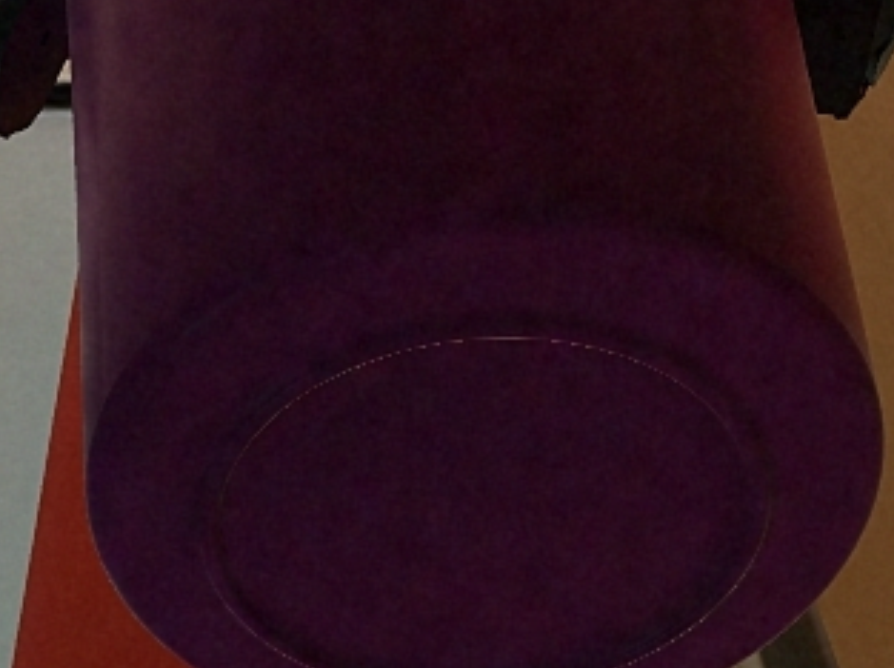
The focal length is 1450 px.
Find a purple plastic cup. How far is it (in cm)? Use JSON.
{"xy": [492, 152], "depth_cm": 8.3}
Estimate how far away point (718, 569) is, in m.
0.10
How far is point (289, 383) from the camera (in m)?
0.09
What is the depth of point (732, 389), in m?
0.09
